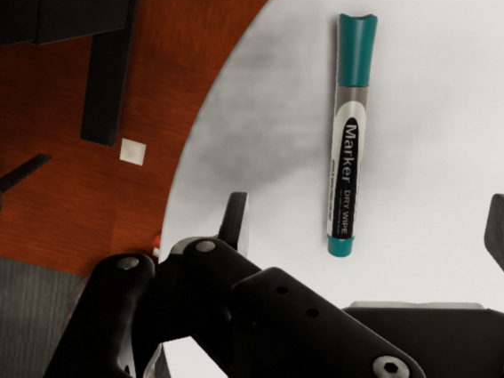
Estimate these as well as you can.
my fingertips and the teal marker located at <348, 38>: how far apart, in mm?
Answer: 78 mm
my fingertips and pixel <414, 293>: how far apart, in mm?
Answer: 131 mm
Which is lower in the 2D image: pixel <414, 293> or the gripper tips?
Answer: pixel <414, 293>
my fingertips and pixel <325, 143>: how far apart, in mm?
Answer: 73 mm
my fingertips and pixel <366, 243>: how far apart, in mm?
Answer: 97 mm
